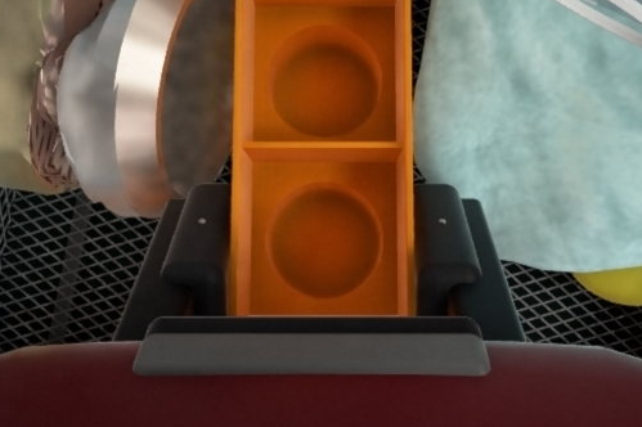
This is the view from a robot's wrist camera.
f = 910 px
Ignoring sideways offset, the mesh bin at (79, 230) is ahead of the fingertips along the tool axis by 3.9 cm.
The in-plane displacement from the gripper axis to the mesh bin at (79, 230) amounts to 6.0 cm to the left and 2.3 cm down.
